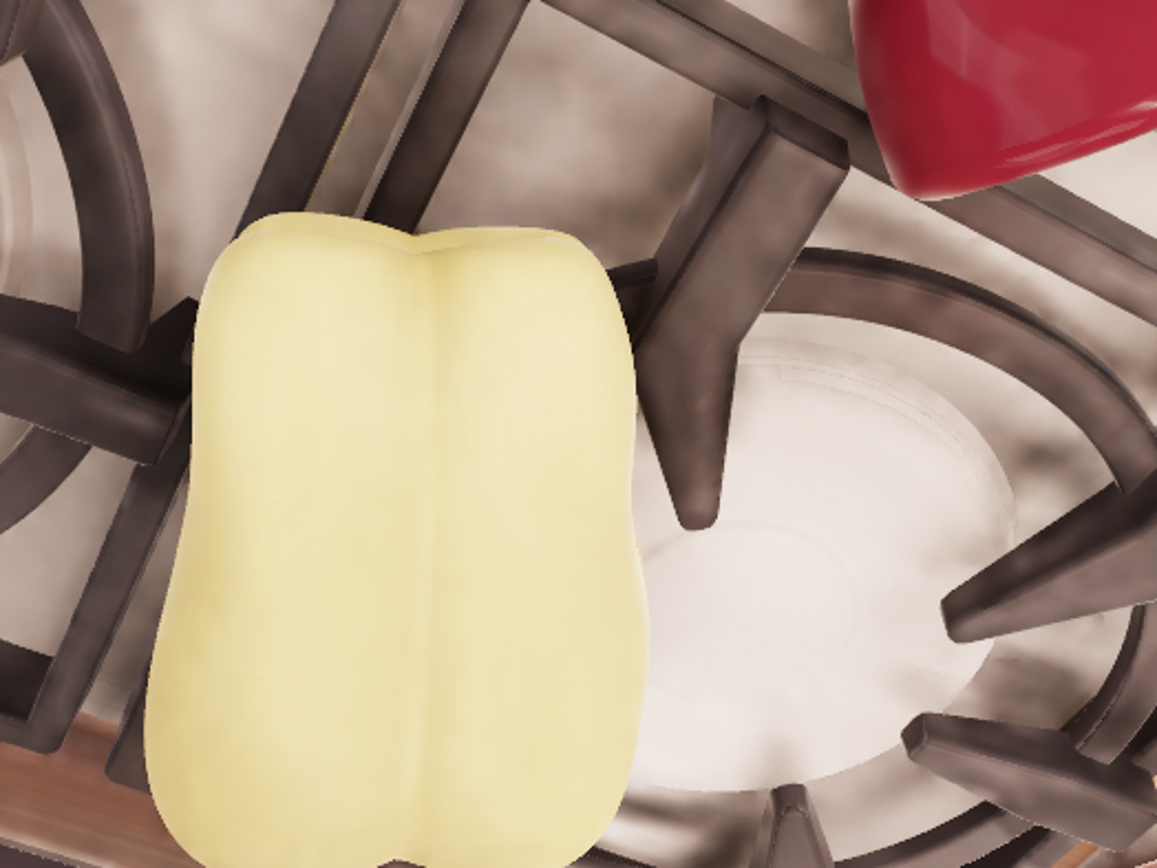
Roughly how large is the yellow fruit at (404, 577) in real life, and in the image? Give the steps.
Physical size ~ 5.8 cm
Opposite edges: (385, 863), (428, 231)
Size in the image = sqrt((428 - 385)**2 + (863 - 231)**2) = 633 px
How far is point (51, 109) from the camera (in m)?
0.13
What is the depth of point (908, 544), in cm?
16.8
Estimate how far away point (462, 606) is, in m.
0.10
